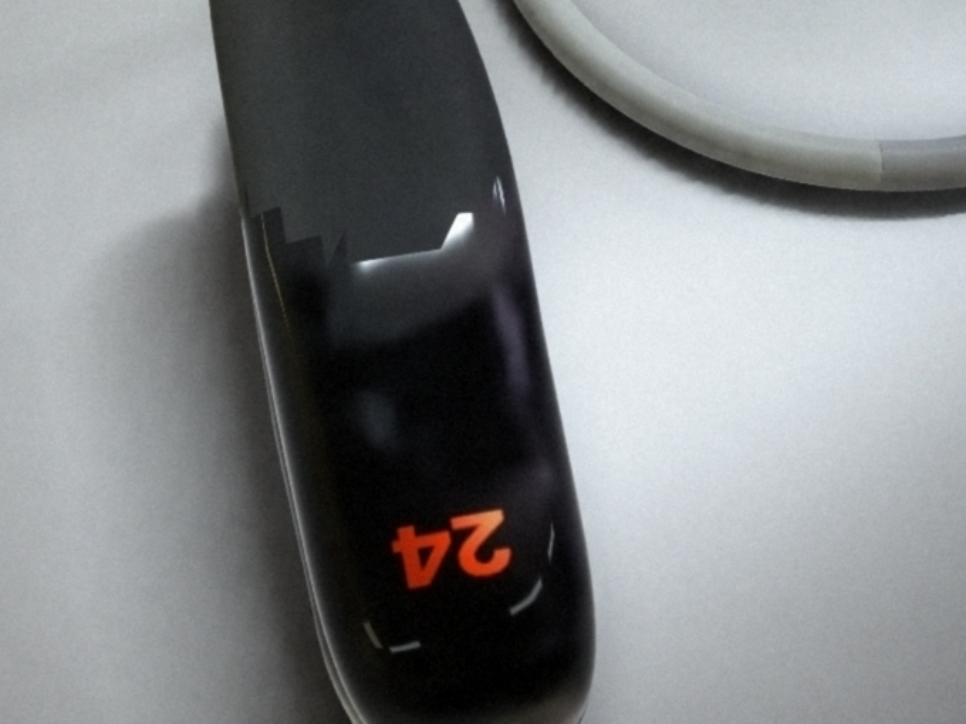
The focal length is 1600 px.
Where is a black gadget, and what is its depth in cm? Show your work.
Pixel: (385, 200)
Opposite edges: (257, 324), (533, 271)
Apparent size = √((533 − 257)² + (324 − 271)²) = 281 px
True size ≈ 3.7 cm
Depth = focal length × true size / apparent size = 1600 × 3.7 / 281 = 21.1 cm
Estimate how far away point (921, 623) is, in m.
0.241
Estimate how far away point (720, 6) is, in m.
0.297
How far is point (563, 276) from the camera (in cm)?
27.1
